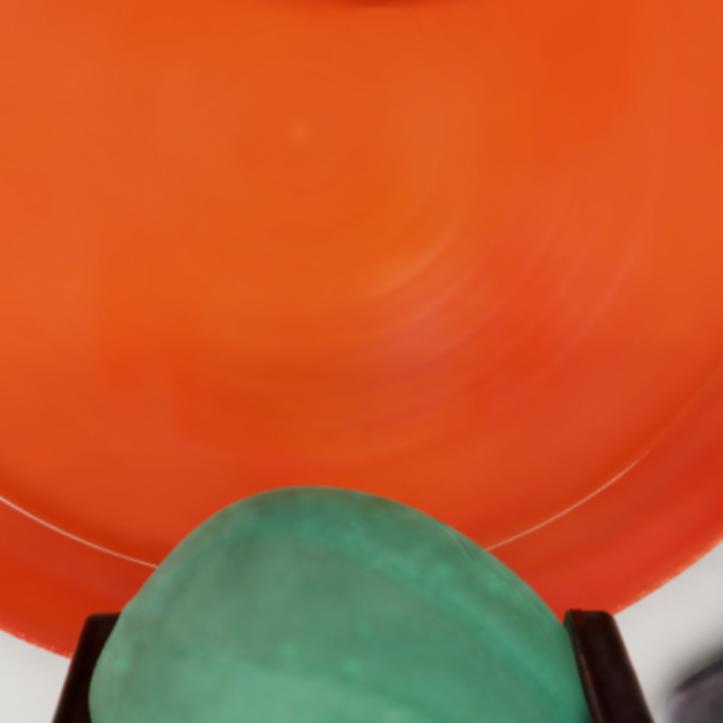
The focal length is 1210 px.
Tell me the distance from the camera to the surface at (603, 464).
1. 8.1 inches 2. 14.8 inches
1

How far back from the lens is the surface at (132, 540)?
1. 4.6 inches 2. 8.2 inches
2

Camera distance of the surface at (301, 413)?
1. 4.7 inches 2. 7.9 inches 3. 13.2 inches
2

